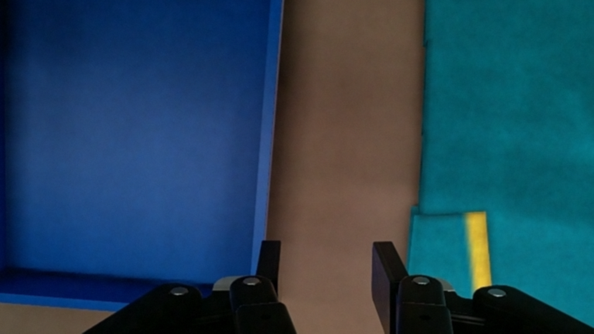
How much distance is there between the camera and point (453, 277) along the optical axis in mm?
456

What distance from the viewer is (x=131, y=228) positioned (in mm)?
454

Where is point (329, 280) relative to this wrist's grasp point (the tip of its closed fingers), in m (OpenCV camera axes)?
(0.017, 0.060, 0.267)

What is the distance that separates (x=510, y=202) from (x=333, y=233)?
14.5cm

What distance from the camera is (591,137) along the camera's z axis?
17.28 inches

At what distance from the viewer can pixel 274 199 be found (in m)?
0.45

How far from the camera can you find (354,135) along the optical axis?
17.49 inches

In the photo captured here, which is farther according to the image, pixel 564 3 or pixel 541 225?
pixel 541 225

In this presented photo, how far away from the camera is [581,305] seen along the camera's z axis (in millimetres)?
465

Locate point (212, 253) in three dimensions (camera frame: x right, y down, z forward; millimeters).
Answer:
(-70, 71, 458)

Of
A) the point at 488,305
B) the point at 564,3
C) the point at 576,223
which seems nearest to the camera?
the point at 488,305

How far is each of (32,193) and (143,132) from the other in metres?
0.10

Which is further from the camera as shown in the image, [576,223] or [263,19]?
[576,223]

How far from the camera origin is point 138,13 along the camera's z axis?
42.3 centimetres

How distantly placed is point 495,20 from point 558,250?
19.4 cm

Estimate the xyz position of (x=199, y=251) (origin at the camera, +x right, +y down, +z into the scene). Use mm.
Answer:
(-80, 70, 458)

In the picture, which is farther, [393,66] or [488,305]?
[393,66]

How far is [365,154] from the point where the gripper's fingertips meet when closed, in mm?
255

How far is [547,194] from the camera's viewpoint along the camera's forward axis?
0.45 m

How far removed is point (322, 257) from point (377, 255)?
28.1 centimetres

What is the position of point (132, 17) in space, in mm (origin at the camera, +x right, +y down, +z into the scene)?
(-125, -114, 424)

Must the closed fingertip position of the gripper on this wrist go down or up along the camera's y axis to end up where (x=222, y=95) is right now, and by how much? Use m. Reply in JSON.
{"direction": "up", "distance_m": 0.091}

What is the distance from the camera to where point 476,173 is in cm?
44.4

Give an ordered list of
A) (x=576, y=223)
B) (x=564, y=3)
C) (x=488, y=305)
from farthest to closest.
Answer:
1. (x=576, y=223)
2. (x=564, y=3)
3. (x=488, y=305)

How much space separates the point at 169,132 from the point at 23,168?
0.12 m

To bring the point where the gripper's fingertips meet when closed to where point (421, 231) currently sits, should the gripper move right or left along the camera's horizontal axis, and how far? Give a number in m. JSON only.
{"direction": "right", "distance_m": 0.089}

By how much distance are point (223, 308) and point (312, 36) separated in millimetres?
315
